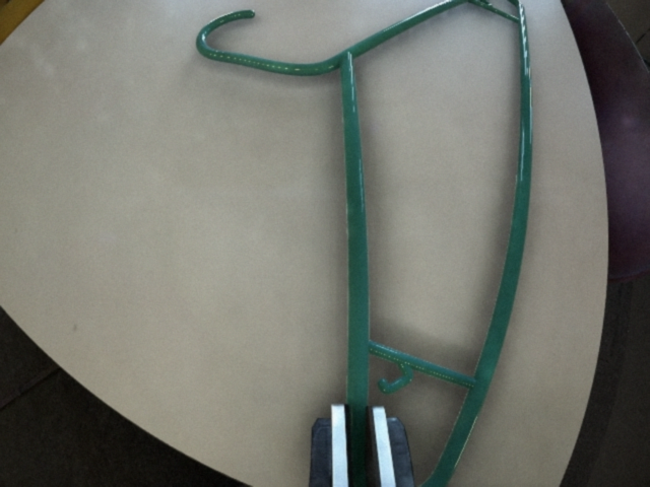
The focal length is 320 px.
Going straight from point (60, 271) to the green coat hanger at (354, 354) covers 6.5 inches.
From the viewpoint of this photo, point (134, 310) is 5.3 inches away.
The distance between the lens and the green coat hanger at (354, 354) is 4.5 inches.
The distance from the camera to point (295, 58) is 7.2 inches.
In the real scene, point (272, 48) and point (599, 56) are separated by 17.9 inches, point to point.
